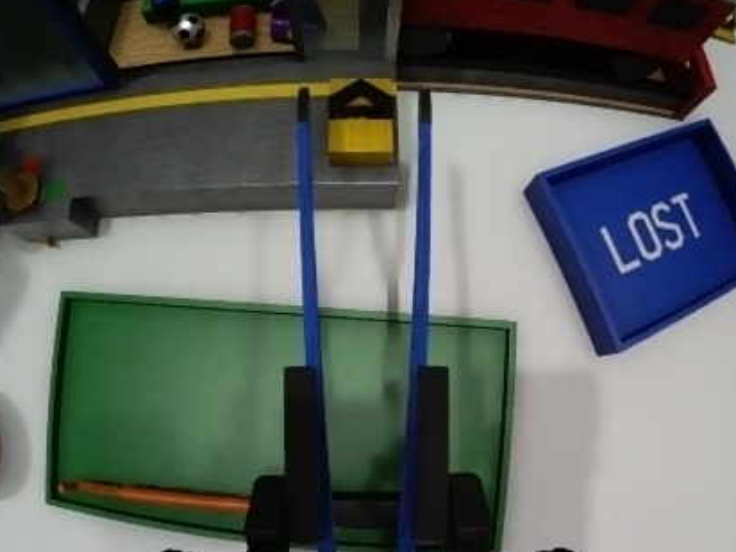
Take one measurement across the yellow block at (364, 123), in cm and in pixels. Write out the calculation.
True span ≈ 3.0 cm
Edge pixels: (328, 123), (392, 123)
Apparent span = 392 - 328 = 64 px
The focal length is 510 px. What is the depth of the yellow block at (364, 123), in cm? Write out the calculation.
Distance from the camera = focal length · true span / apparent span = 510 · 3.0 / 64 = 23.9 cm
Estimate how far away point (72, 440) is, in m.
0.253
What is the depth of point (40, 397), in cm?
26.0
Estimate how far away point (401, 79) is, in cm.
28.1
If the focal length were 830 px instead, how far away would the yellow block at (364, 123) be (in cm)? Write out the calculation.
Distance from the camera = focal length · true span / apparent span = 830 · 3.0 / 64 = 38.9 cm
